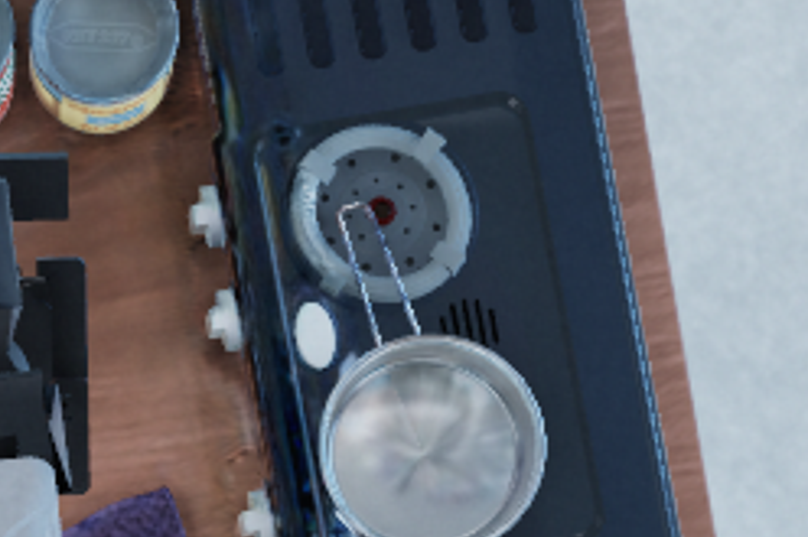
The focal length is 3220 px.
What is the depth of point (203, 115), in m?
1.494
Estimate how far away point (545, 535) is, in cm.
143.5
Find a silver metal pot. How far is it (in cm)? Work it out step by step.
Pixel: (395, 427)
Edges: (342, 376), (531, 391)
Apparent size = √((531 - 342)² + (391 - 376)²) = 190 px
Real size ≈ 8.2 cm
Depth = focal length × real size / apparent size = 3220 × 8.2 / 190 = 139.0 cm
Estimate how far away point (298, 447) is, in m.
1.438
